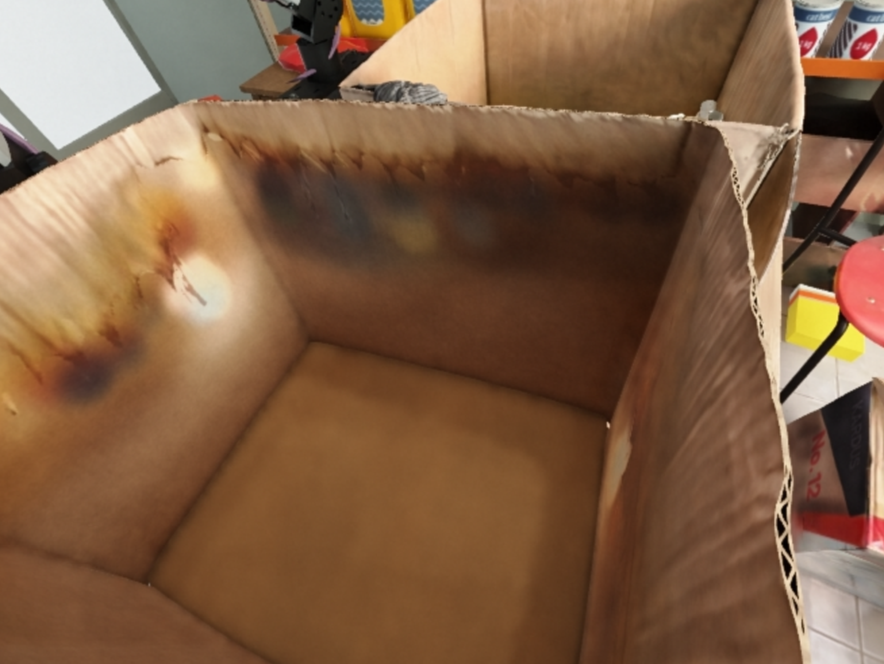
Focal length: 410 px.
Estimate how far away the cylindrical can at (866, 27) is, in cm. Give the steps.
Physical span ≈ 9.3 cm
Edge pixels: (847, 15), (883, 38)
Apparent span = sqrt((883 - 847)^2 + (38 - 15)^2) = 43 px
Depth = focal length * physical span / apparent span = 410 * 9.3 / 43 = 88.7 cm
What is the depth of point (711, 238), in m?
0.200
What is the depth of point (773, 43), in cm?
47.2
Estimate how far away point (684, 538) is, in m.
0.145
